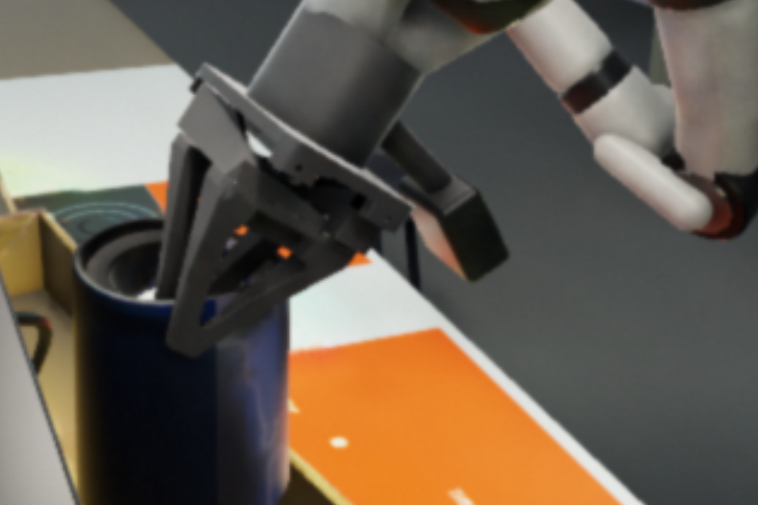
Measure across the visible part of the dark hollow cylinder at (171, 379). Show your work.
Real span ≈ 9.2 cm
Edges: (75, 379), (289, 379)
Apparent span = 289 − 75 = 214 px
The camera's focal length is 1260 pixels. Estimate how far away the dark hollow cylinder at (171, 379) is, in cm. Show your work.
Depth = focal length × real span / apparent span = 1260 × 9.2 / 214 = 54.2 cm
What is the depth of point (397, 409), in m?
1.072
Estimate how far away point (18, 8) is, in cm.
237.2
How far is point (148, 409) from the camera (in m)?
0.521
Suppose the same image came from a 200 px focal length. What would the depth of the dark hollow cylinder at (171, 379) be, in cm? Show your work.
Depth = focal length × real span / apparent span = 200 × 9.2 / 214 = 8.6 cm
